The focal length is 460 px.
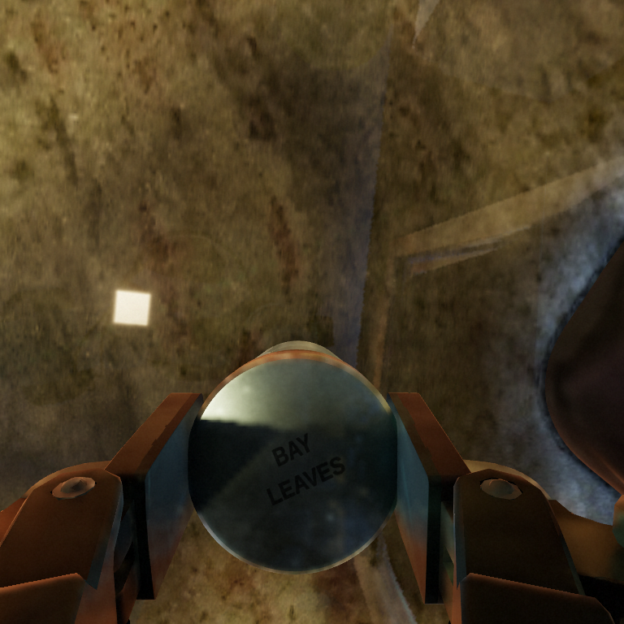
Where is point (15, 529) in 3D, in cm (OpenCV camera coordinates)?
(-3.4, 2.5, 5.2)

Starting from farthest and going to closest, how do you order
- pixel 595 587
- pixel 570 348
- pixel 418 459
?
pixel 570 348
pixel 418 459
pixel 595 587

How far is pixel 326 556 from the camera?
91 millimetres

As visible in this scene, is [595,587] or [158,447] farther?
[158,447]

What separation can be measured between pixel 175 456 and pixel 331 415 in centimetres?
3.1

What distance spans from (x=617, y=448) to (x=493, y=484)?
0.649 feet

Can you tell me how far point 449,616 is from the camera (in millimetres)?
65

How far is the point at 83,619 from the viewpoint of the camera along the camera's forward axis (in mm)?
39

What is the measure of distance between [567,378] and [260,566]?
19.5 centimetres

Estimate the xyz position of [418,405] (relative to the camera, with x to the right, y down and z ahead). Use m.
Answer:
(0.022, 0.019, 0.095)

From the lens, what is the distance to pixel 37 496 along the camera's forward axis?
0.194ft

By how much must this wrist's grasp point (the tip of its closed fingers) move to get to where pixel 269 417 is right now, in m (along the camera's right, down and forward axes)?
(-0.005, -0.007, -0.016)

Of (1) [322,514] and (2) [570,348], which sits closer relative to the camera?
(1) [322,514]

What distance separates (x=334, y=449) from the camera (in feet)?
0.302

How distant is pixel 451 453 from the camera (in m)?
0.075

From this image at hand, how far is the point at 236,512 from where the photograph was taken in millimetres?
91

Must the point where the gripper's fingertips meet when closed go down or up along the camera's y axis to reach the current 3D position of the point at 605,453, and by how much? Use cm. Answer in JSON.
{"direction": "down", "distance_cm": 4.0}

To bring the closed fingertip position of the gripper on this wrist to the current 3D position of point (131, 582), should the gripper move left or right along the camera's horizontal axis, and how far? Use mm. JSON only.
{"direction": "left", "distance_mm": 23}

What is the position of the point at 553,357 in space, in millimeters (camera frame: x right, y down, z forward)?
(125, 24, 238)

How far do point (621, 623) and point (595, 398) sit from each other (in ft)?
0.624

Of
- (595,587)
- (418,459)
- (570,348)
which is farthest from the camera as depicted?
(570,348)

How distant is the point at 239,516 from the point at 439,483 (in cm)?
4.3

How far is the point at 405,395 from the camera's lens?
101mm

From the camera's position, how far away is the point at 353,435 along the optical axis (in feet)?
0.303

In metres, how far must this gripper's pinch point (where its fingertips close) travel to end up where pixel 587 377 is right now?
0.176

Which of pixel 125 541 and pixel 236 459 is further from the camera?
pixel 236 459
